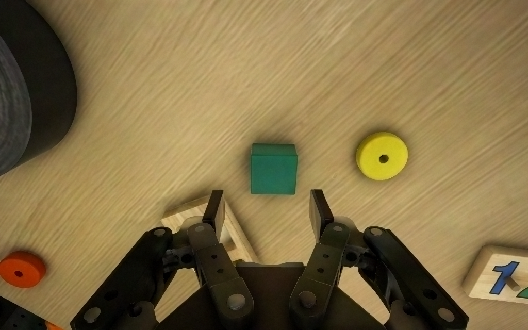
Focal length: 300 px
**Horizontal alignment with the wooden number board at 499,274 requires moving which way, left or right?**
right

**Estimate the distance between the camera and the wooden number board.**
10.8 in

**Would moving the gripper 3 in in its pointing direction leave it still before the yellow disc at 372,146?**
no

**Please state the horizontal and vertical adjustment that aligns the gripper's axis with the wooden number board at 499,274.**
right: 8.3 in; down: 3.9 in

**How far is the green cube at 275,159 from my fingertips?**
1.1 in

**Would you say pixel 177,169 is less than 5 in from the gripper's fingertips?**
yes

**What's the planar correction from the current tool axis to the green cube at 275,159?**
right: 0.2 in; up: 0.8 in

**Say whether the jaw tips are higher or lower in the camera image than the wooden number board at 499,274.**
higher

